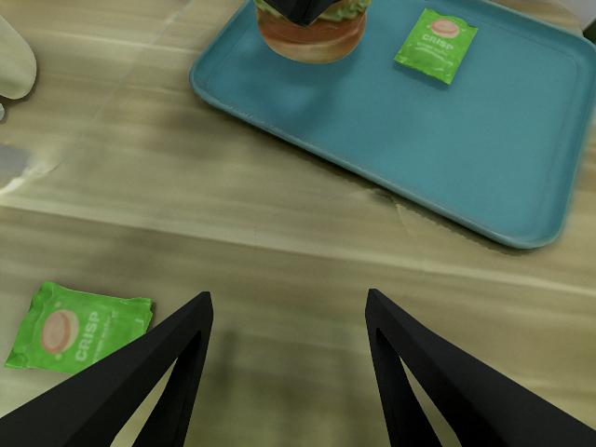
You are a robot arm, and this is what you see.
Question: Could you check which is nearer to the camera, the green cookie packet at (437, 41) or the spot at (382, 360)?
Answer: The spot at (382, 360)

Question: The spot at (393, 168) is how far from the camera?
Answer: Roughly 212 mm

Question: Can you measure the spot at (393, 168) to the green cookie packet at (437, 41)?
Answer: Roughly 119 mm

